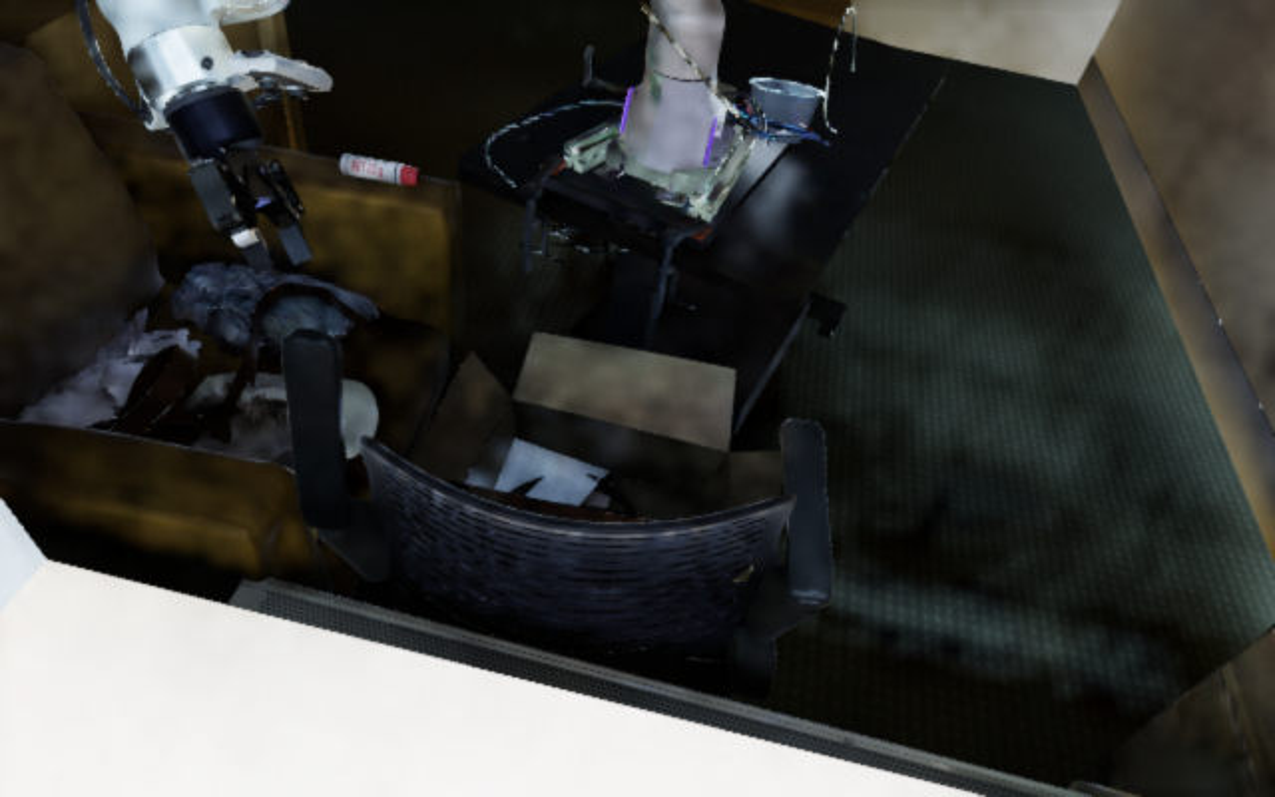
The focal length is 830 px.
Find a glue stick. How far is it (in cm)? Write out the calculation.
Position in the image: (361, 170)
Endpoints: (340, 163), (420, 177)
Span in pixels = √((420 − 340)² + (177 − 163)²) = 81 px
Physical span ≈ 13.1 cm
Distance = focal length × physical span ÷ span in pixels = 830 × 13.1 ÷ 81 = 134.2 cm
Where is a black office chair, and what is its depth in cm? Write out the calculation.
Position in the image: (423, 556)
Endpoints: (295, 472), (832, 571)
Span in pixels = √((832 − 295)² + (571 − 472)²) = 546 px
Physical span ≈ 58.2 cm
Distance = focal length × physical span ÷ span in pixels = 830 × 58.2 ÷ 546 = 88.5 cm
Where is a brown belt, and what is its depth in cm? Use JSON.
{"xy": [174, 367], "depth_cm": 121.0}
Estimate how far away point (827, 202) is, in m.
1.399
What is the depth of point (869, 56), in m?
1.882
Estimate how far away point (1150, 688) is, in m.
1.670
